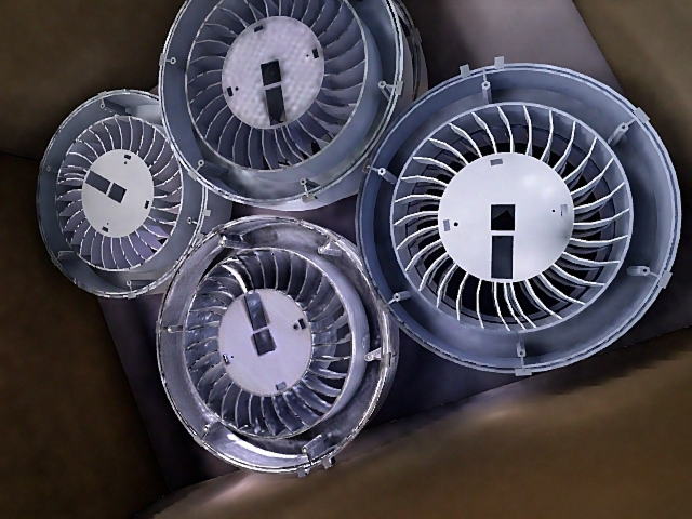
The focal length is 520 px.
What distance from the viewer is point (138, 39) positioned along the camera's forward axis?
0.381 meters

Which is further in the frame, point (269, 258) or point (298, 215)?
point (298, 215)

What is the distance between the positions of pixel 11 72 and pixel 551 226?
365 mm

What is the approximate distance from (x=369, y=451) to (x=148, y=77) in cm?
33.7

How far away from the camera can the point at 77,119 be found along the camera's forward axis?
0.415 meters

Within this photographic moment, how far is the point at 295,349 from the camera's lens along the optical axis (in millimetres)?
317

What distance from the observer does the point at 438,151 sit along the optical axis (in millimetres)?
313

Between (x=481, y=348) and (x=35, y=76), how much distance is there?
14.07 inches

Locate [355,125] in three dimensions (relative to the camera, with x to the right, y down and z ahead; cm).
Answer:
(0.5, -7.8, 30.2)

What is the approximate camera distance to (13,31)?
1.074 ft

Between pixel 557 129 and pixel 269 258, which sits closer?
pixel 557 129

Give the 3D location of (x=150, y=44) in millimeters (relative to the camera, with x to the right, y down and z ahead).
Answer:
(-147, -162, 392)

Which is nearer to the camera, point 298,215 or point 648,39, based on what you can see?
point 648,39

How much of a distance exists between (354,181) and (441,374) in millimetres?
150

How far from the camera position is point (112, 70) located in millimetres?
400

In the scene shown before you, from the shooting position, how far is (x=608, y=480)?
15.9cm

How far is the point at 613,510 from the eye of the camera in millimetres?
141
